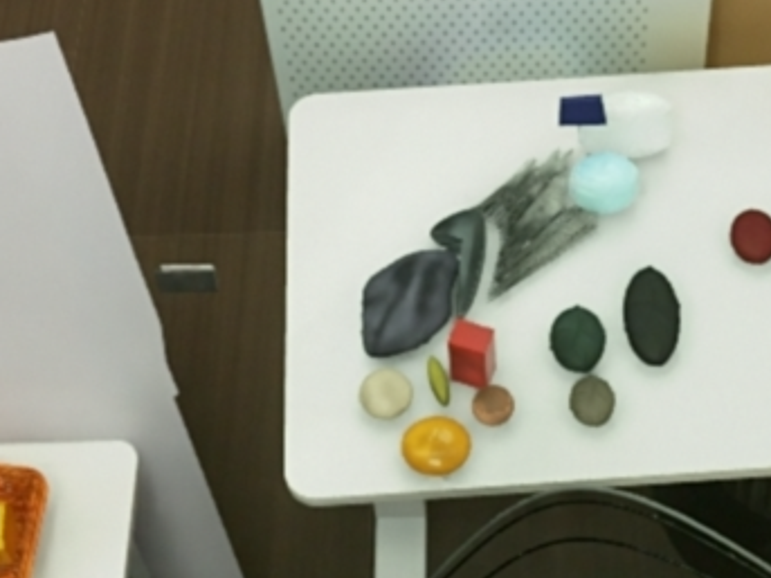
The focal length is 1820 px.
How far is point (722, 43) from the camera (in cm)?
280.7
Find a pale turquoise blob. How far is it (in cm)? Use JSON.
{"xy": [605, 192], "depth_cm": 231.9}
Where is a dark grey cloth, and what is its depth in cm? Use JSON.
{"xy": [428, 282], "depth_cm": 227.0}
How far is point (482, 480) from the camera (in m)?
2.15
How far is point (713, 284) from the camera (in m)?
2.31
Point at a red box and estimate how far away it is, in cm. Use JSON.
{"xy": [479, 358], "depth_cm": 216.2}
